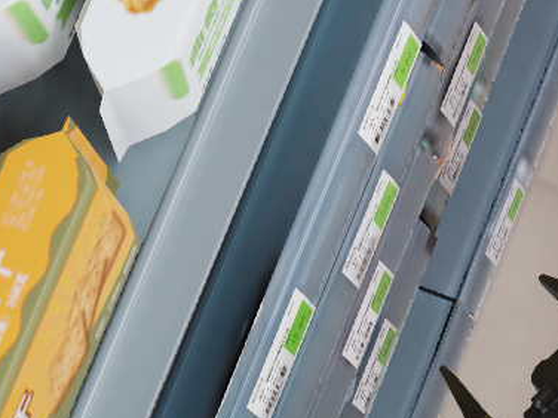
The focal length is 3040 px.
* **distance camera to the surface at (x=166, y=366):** 1.38 m
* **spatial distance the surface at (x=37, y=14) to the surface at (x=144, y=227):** 0.11 m
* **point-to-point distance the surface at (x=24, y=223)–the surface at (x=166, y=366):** 0.15 m
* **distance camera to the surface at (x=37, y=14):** 1.31 m
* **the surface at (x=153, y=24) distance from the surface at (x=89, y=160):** 0.07 m
